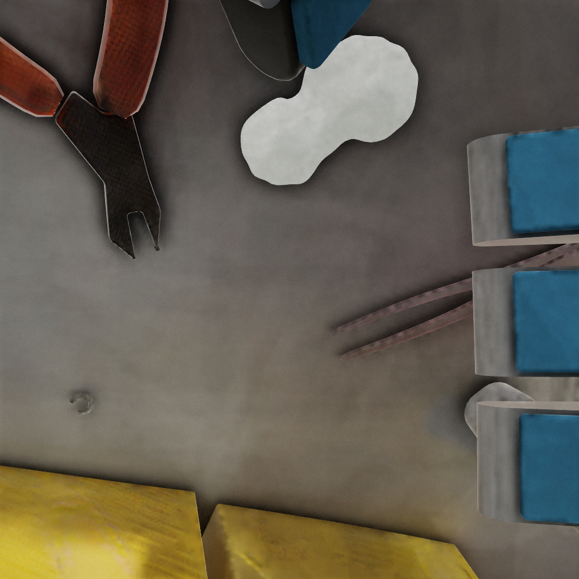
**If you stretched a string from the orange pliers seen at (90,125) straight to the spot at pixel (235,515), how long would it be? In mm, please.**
About 128 mm.

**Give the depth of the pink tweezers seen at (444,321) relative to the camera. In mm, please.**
About 185 mm.

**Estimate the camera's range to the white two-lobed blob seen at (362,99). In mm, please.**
About 135 mm.

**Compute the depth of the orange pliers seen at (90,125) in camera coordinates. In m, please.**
About 0.136 m.

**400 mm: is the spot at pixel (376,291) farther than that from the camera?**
Nope.

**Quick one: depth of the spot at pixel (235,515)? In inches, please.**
About 7.4 in.

